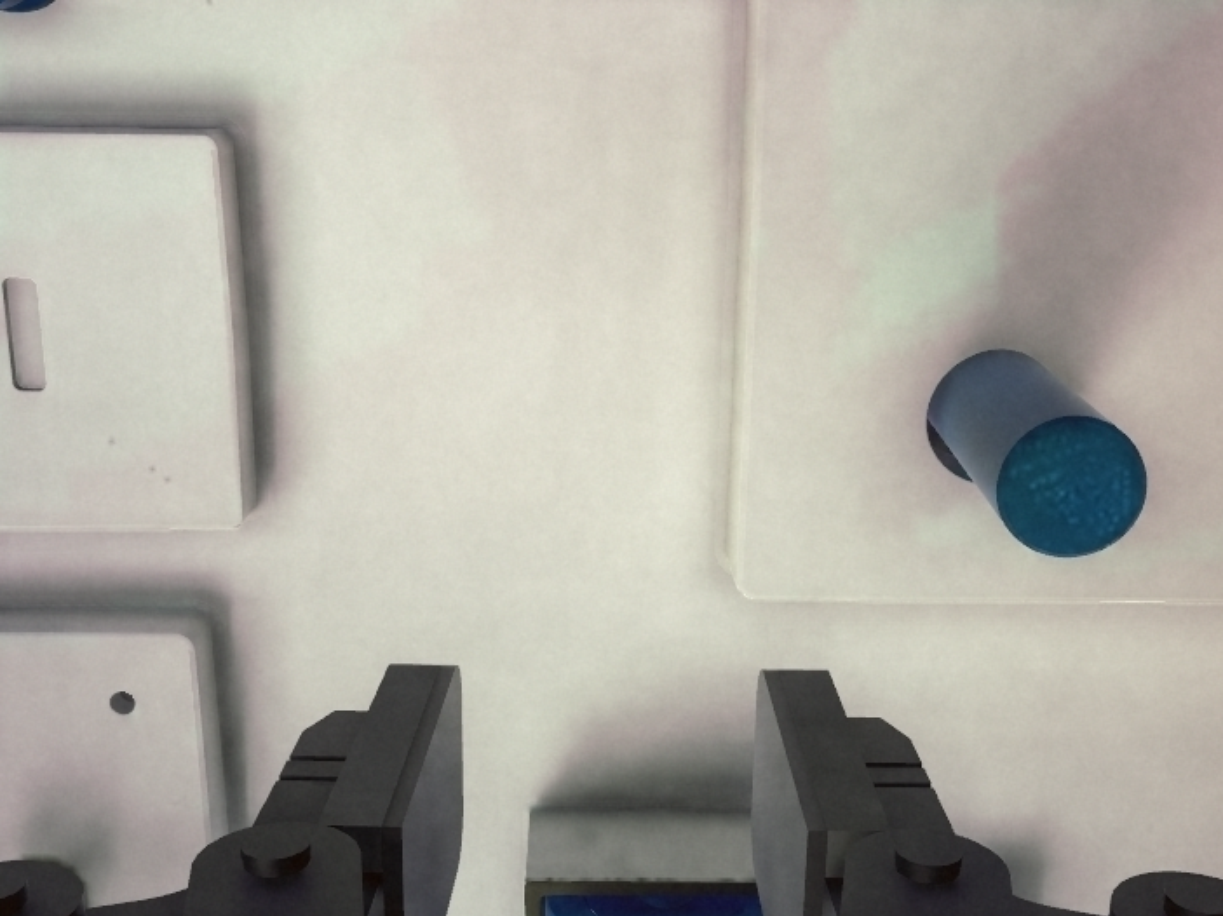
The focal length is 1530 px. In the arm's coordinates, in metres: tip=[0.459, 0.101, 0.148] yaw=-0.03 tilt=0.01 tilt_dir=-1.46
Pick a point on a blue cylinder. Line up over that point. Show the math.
Blue cylinder: pixel (1098, 472)
Going straight down, the gripper lands at: (613, 570)
Error right in the picture ≈ 0.050 m
Error up in the picture ≈ 0.029 m
Picture right, in the arm's axes = (cos(yaw), sin(yaw)) = (cos(-0.03), sin(-0.03)) = (1.000, -0.030)
Picture up, in the arm's axes = (-sin(yaw), cos(yaw)) = (0.030, 1.000)
Move = error right × picture right + error up × picture up = 0.050 × (1.000, -0.030) + 0.029 × (0.030, 1.000) = (0.051, 0.028) m
Goal = tip + move = (0.459, 0.101) + (0.051, 0.028) = (0.510, 0.129) m
Distance to move = √(0.051² + 0.028²) = 0.058 m
Lined up to begin with (within 0.02 m)? 0.058 ≥ 0.02, so no
